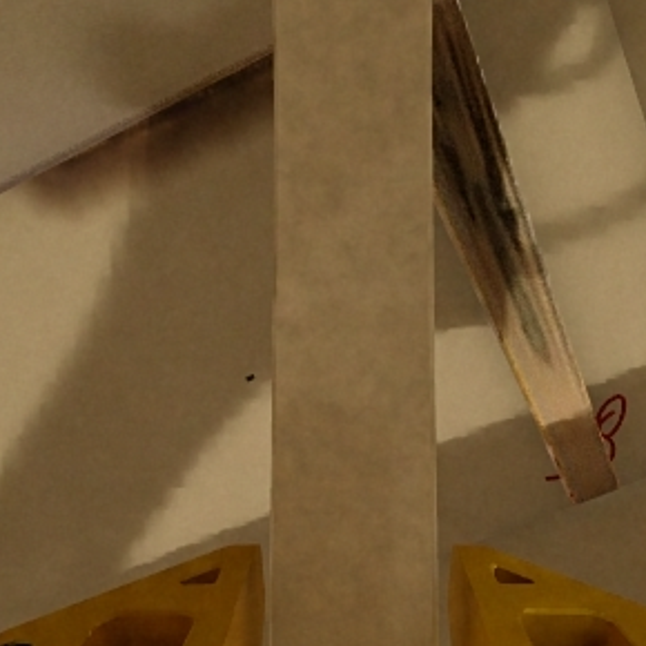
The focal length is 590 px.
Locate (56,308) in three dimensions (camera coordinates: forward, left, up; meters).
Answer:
(0.224, 0.098, 0.004)

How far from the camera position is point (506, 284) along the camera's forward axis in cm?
19.2

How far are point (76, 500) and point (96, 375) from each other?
5.4 cm

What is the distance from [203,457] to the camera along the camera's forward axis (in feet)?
0.756

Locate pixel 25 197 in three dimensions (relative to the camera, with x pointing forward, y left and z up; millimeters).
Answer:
(217, 105, 43)

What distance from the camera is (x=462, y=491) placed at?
0.225 metres

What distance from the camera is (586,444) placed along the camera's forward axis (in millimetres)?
205

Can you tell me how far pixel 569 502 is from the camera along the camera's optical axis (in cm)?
22.2

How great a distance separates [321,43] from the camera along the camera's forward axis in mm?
69

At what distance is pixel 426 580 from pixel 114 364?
178 millimetres

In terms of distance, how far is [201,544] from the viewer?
238 mm

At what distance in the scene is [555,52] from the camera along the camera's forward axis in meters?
0.194
